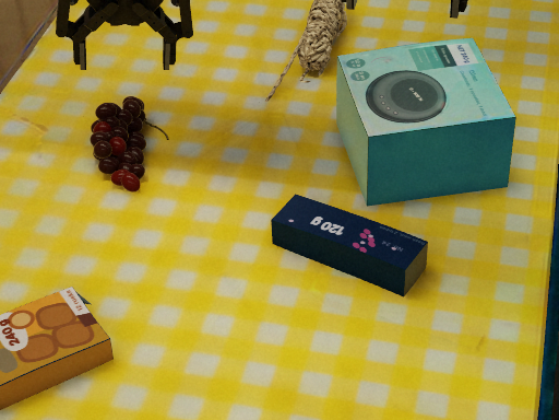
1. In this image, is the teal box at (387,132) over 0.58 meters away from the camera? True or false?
true
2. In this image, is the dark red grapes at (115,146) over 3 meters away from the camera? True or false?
false
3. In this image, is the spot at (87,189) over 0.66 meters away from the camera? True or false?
true
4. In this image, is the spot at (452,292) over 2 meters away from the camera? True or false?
false
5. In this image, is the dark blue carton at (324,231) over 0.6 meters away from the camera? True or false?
true
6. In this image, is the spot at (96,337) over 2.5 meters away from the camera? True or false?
false
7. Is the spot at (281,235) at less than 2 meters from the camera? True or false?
true
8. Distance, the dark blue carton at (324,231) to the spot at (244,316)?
~0.12 meters
